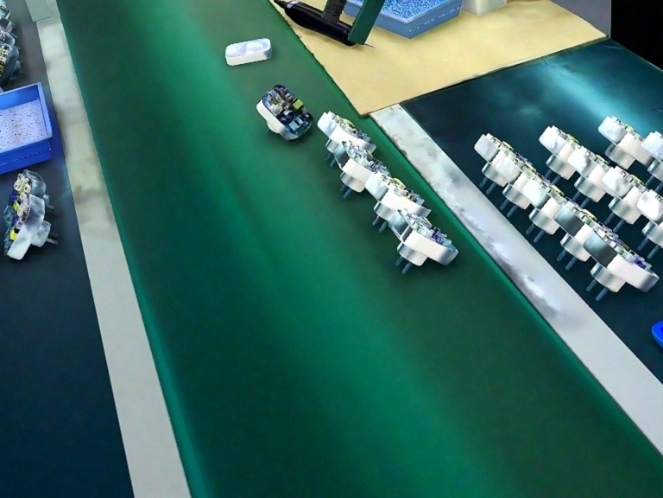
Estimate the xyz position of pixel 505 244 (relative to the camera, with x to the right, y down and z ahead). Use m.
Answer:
(0.211, -0.006, 1.141)

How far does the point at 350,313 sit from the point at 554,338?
0.233 metres

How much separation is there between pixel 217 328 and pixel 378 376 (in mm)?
217

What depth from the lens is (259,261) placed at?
1203 millimetres

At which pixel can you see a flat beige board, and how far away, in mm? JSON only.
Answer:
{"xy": [483, 55], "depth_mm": 1541}

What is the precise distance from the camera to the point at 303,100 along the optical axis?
1.534 metres

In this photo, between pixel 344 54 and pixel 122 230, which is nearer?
pixel 122 230

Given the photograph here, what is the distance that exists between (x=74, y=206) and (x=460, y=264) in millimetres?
588

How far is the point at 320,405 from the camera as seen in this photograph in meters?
0.984

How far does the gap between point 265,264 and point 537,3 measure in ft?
2.602

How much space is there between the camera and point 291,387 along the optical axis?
1012mm

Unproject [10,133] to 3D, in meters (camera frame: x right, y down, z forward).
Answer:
(-0.529, -0.190, 1.556)

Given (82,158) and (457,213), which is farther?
(82,158)

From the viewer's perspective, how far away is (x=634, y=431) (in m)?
0.891

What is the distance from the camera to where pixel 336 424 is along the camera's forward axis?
96.0cm

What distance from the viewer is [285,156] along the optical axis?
4.595ft

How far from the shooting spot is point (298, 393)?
1.003 meters

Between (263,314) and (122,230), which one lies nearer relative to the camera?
(263,314)
